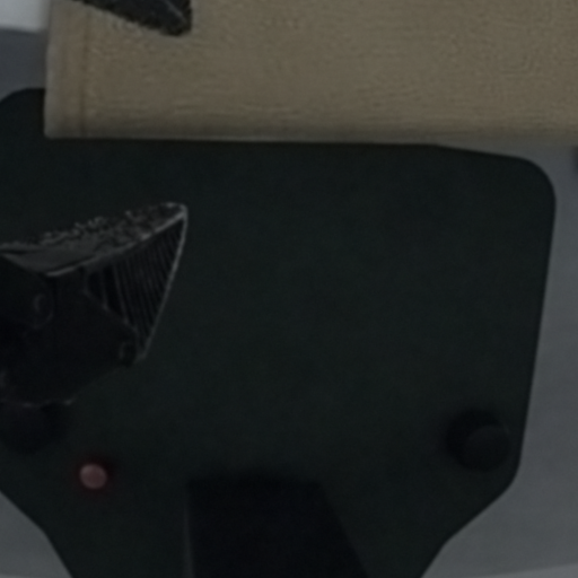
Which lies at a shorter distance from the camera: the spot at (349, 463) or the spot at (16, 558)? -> spot at (349, 463)
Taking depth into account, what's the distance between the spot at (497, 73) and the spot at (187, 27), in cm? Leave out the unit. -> 11.5
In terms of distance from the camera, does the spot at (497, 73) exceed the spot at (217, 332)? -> No.
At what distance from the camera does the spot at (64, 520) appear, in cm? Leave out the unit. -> 74.2
